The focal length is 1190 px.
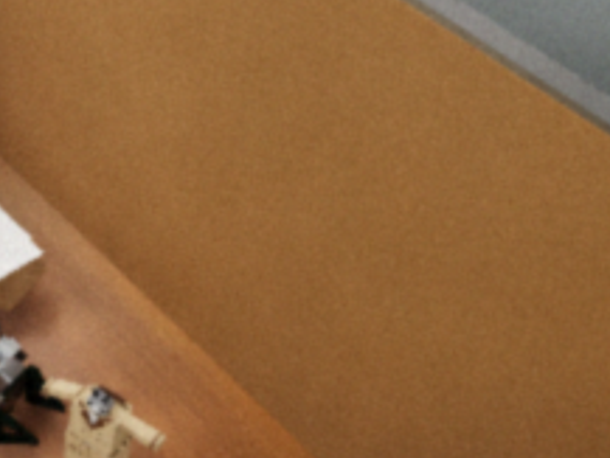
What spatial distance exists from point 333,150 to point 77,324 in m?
0.65

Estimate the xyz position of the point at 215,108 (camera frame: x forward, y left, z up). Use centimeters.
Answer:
(163.3, 12.5, 16.7)

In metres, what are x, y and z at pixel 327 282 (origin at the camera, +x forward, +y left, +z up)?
(1.617, -0.029, -0.072)

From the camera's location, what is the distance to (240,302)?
1794mm

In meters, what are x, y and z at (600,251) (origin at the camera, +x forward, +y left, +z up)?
(1.261, -0.304, -0.023)

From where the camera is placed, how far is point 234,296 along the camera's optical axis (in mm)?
1798

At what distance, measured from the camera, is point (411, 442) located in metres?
1.63

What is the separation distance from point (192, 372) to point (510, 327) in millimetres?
657

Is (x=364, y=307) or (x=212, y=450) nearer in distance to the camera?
(x=364, y=307)

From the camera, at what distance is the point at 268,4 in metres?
1.46

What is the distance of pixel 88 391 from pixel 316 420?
1.155 ft

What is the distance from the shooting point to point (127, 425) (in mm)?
1609

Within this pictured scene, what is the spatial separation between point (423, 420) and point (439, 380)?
86mm

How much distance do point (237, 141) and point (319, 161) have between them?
0.16 m

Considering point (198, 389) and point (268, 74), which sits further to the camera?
point (198, 389)

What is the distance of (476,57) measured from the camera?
1.27 m

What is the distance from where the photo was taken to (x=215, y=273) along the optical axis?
181.2 centimetres

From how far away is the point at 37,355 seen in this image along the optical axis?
186.5 cm

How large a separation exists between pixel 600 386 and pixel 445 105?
353mm

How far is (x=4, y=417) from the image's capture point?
1682 millimetres

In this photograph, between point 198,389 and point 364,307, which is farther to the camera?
point 198,389
